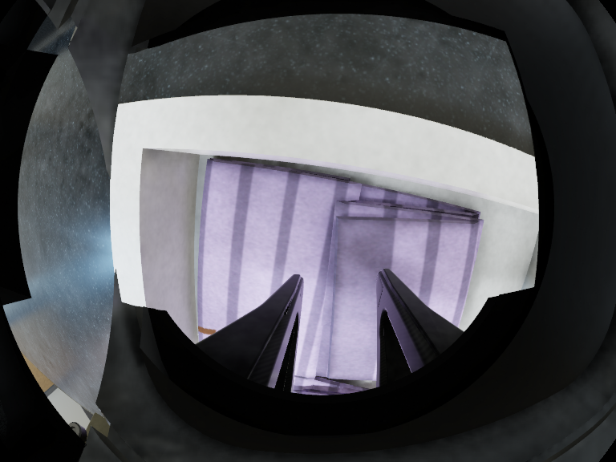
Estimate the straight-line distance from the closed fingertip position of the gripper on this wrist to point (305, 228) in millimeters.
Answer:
43

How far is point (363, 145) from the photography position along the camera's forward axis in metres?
0.084

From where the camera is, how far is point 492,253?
0.139 m

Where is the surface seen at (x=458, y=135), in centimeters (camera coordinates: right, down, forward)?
(5.6, -3.5, 7.9)

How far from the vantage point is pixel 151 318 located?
0.014 m

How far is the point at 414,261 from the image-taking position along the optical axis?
0.127 m

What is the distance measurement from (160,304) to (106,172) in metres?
0.125

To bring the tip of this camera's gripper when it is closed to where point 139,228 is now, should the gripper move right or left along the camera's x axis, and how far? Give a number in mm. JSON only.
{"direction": "left", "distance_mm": 89}

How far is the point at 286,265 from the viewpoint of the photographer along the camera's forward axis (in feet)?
0.472

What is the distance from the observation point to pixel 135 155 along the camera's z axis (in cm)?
9.2

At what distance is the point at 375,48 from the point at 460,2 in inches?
6.05

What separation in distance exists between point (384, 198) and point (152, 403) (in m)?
0.136

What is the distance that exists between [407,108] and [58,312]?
430mm

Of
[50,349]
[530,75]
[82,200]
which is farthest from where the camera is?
[50,349]

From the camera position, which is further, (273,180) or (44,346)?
(44,346)

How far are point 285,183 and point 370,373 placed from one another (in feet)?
0.425

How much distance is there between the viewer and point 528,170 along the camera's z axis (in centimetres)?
7.7

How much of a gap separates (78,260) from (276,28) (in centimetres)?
26.8

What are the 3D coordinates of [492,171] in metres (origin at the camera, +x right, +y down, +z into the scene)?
(0.072, -0.023, 0.080)

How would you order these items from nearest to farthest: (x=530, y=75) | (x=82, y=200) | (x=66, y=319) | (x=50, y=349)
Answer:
(x=530, y=75) → (x=82, y=200) → (x=66, y=319) → (x=50, y=349)

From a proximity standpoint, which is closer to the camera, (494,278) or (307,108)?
(307,108)

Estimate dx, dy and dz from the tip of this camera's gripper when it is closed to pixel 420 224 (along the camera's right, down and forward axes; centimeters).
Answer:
(4.6, -2.8, 1.7)

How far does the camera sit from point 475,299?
0.480 ft

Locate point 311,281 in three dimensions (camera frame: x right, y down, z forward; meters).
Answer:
(0.002, 0.029, 0.144)

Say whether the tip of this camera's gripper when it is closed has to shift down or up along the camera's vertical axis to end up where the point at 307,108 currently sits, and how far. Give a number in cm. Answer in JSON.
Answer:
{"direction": "up", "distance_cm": 6.7}

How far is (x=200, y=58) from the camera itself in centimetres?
13.5

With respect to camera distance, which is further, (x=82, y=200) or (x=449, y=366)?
(x=82, y=200)
